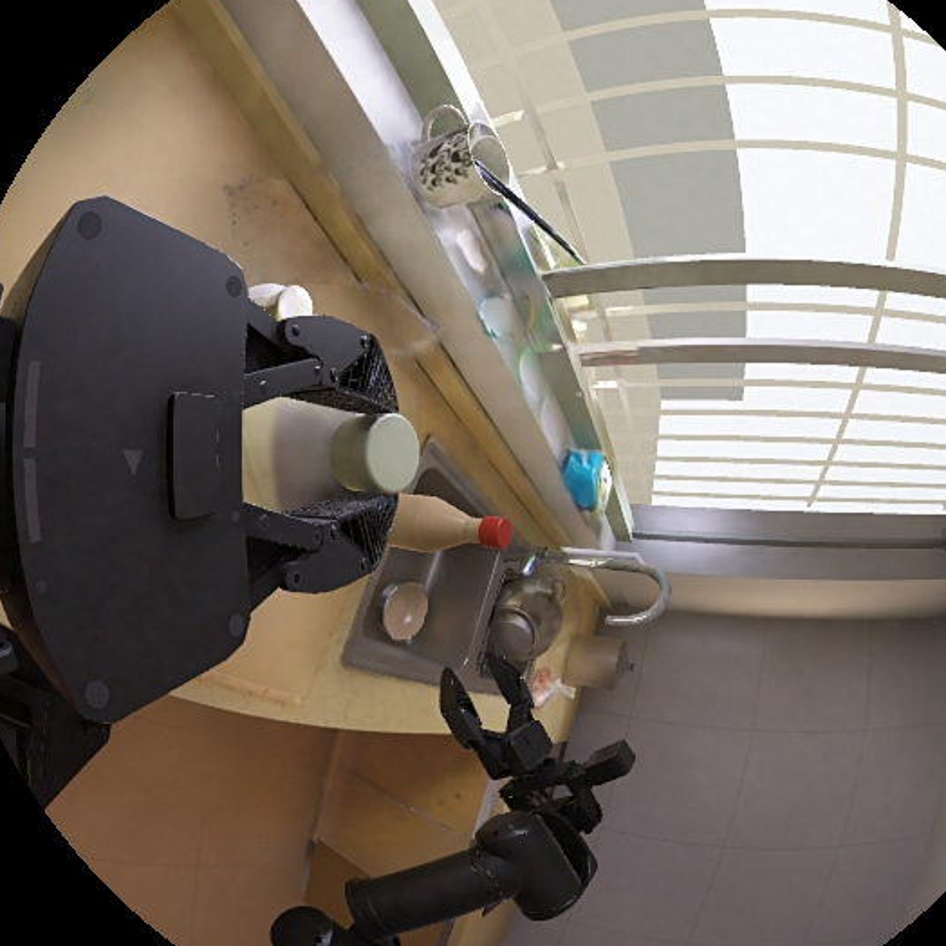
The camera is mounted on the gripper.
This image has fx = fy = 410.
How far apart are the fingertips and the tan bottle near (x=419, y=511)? approximately 9.3 in
